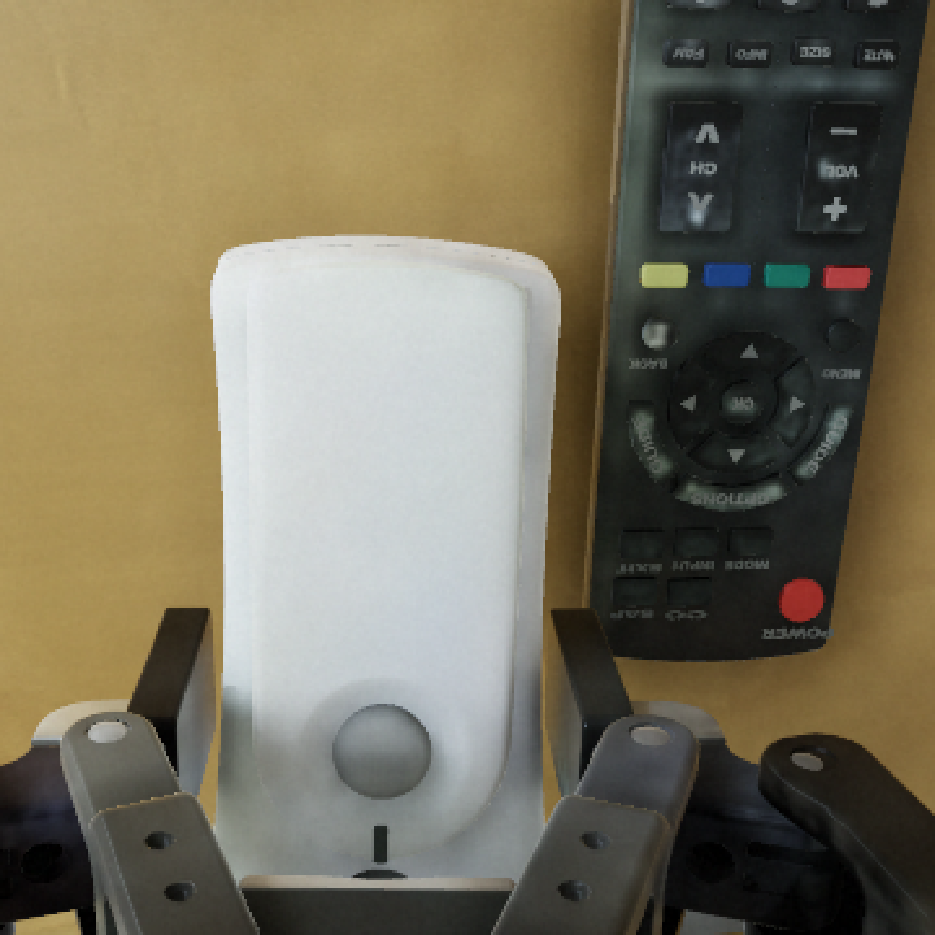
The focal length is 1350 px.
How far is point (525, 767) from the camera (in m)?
0.20
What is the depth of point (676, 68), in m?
0.22
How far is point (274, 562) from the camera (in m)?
0.18
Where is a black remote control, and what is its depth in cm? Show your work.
Pixel: (749, 331)
Edge pixels: (603, 318), (877, 336)
Apparent size = √((877 − 603)² + (336 − 318)²) = 275 px
Real size ≈ 4.9 cm
Distance = focal length × real size / apparent size = 1350 × 4.9 / 275 = 24.1 cm
